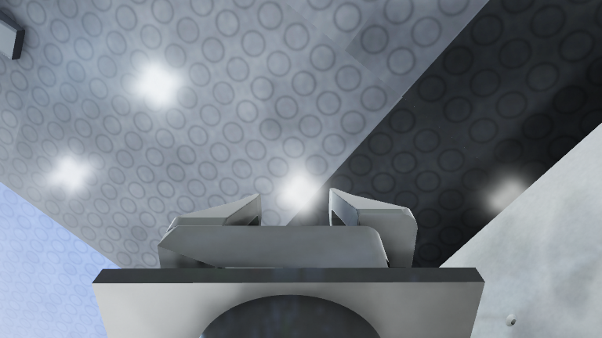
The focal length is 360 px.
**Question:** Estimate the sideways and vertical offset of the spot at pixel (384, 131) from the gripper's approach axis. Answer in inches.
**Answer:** 3.7 to the right / 1.0 down

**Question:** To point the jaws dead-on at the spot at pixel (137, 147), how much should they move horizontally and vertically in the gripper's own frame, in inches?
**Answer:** 8.4 to the left / 2.8 down

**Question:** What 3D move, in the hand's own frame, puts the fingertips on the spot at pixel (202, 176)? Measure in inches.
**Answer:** 5.0 to the left / 4.1 down / 10.1 forward

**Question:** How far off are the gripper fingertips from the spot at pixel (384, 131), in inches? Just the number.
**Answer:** 8.8

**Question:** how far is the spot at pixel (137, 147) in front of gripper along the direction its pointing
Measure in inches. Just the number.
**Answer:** 10.9

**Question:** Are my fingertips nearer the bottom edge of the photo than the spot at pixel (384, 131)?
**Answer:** yes

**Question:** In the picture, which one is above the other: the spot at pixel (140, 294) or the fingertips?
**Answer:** the fingertips

